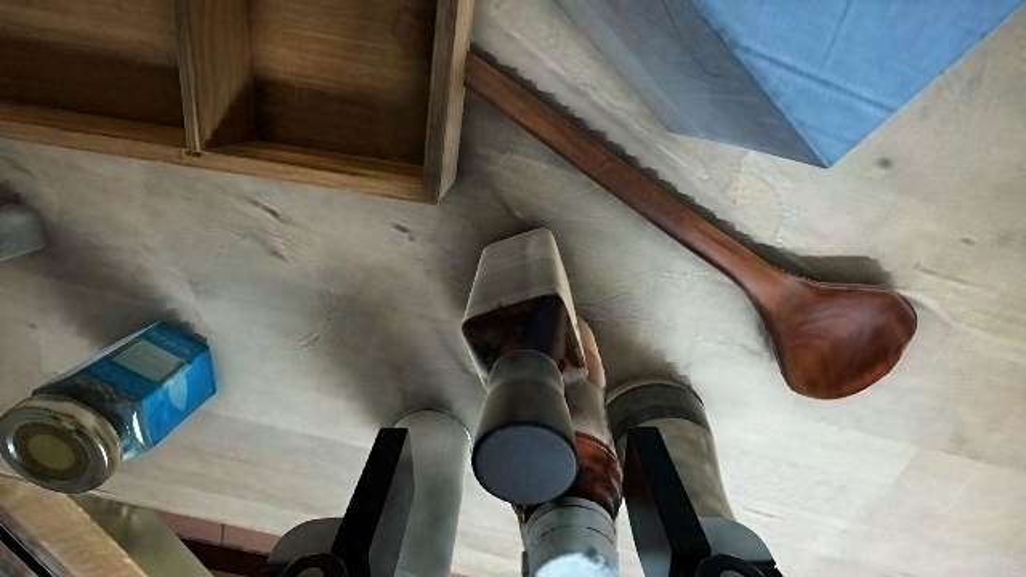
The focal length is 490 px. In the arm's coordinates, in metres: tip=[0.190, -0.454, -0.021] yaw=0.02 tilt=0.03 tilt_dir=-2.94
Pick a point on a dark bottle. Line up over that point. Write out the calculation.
Dark bottle: pixel (504, 297)
Where the gripper would land: (520, 348)
Error right in the picture ≈ -0.006 m
Error up in the picture ≈ 0.017 m
Picture right, in the arm's axes = (cos(yaw), sin(yaw)) = (cos(0.02), sin(0.02)) = (1.000, 0.020)
Picture up, in the arm's axes = (-sin(yaw), cos(yaw)) = (-0.020, 1.000)
Move = error right × picture right + error up × picture up = -0.006 × (1.000, 0.020) + 0.017 × (-0.020, 1.000) = (-0.006, 0.017) m
New position = tip + move = (0.190, -0.454) + (-0.006, 0.017) = (0.184, -0.437) m
Distance to move = √((-0.006)² + 0.017²) = 0.018 m
Lined up before the move (within 0.02 m)? 0.018 < 0.02, so yes
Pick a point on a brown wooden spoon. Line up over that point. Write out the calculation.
Brown wooden spoon: pixel (815, 343)
Where the gripper would land: (520, 348)
Error right in the picture ≈ 0.162 m
Error up in the picture ≈ -0.040 m
Picture right, in the arm's axes = (cos(yaw), sin(yaw)) = (cos(0.02), sin(0.02)) = (1.000, 0.020)
Picture up, in the arm's axes = (-sin(yaw), cos(yaw)) = (-0.020, 1.000)
Move = error right × picture right + error up × picture up = 0.162 × (1.000, 0.020) + (-0.040) × (-0.020, 1.000) = (0.163, -0.037) m
New position = tip + move = (0.190, -0.454) + (0.163, -0.037) = (0.353, -0.491) m
Distance to move = √(0.163² + (-0.037)²) = 0.167 m
Lined up before the move (within 0.02 m)? 0.167 ≥ 0.02, so no
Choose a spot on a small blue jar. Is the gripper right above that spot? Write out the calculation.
Small blue jar: pixel (175, 369)
Where the gripper would land: (520, 348)
Error right in the picture ≈ -0.182 m
Error up in the picture ≈ -0.049 m
Picture right, in the arm's axes = (cos(yaw), sin(yaw)) = (cos(0.02), sin(0.02)) = (1.000, 0.020)
Picture up, in the arm's axes = (-sin(yaw), cos(yaw)) = (-0.020, 1.000)
Move = error right × picture right + error up × picture up = -0.182 × (1.000, 0.020) + (-0.049) × (-0.020, 1.000) = (-0.181, -0.053) m
New position = tip + move = (0.190, -0.454) + (-0.181, -0.053) = (0.009, -0.507) m
Distance to move = √((-0.181)² + (-0.053)²) = 0.189 m
Lined up (within 0.02 m)? 0.189 ≥ 0.02, so no
